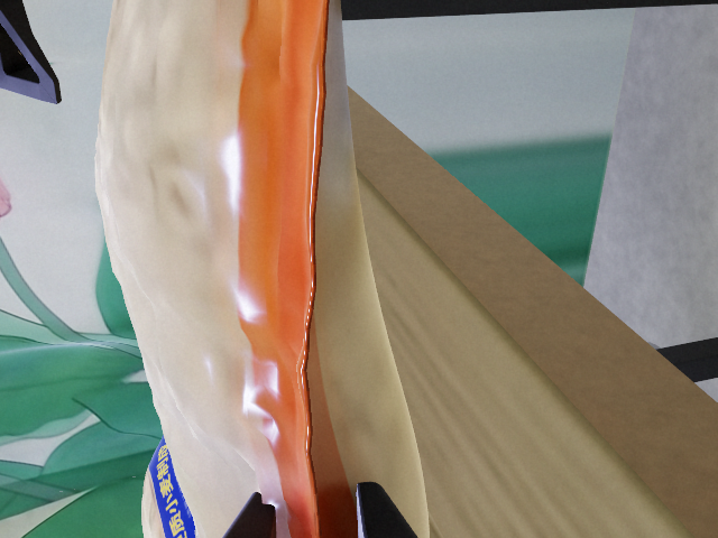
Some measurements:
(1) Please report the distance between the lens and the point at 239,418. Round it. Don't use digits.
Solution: four inches
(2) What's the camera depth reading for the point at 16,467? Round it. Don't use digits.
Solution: thirty-six inches
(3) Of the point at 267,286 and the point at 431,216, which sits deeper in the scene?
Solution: the point at 431,216
